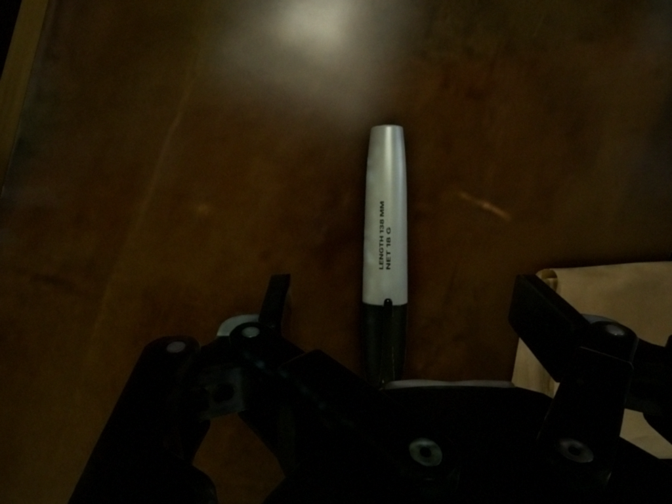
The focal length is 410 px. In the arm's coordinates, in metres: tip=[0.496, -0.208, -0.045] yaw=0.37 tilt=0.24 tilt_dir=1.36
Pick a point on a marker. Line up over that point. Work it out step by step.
Marker: at (385, 203)
Going straight down, the gripper lands at: (381, 270)
Offset right in the picture ≈ 0.002 m
Offset up in the picture ≈ 0.032 m
Picture right, in the arm's axes = (cos(yaw), sin(yaw)) = (cos(0.37), sin(0.37)) = (0.932, 0.362)
Picture up, in the arm's axes = (-sin(yaw), cos(yaw)) = (-0.362, 0.932)
Move = offset right · picture right + offset up · picture up = 0.002 · (0.932, 0.362) + 0.032 · (-0.362, 0.932) = (-0.010, 0.031) m
Target = tip + move = (0.496, -0.208) + (-0.010, 0.031) = (0.486, -0.177) m
Length of the move = √((-0.010)² + 0.031²) = 0.033 m
Lined up before the move (within 0.02 m)? 0.033 ≥ 0.02, so no
